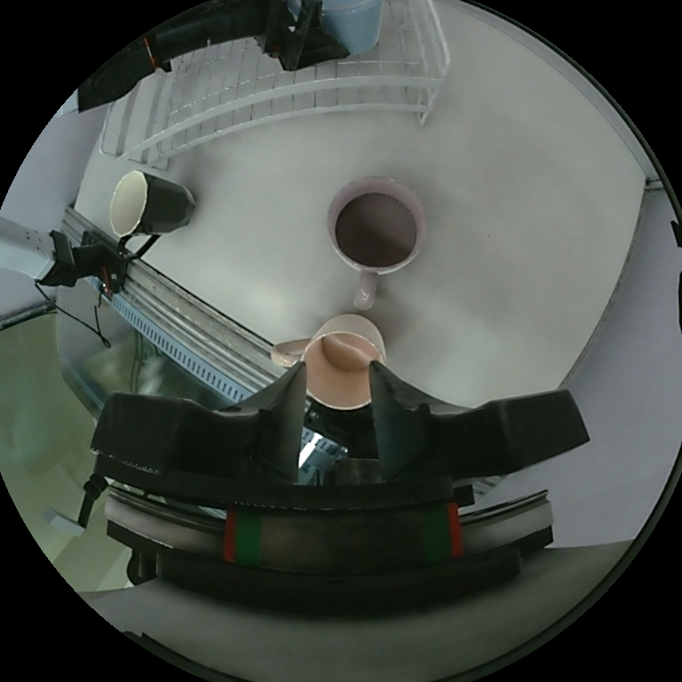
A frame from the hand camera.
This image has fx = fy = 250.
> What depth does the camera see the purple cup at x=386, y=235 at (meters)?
0.276
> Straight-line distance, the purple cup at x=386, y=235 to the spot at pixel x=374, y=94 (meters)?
0.213
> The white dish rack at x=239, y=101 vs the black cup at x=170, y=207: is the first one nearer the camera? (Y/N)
Y
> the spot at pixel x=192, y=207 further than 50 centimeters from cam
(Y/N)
N
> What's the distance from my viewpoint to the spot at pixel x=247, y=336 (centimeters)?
34.6
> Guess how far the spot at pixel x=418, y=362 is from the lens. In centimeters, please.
33.0
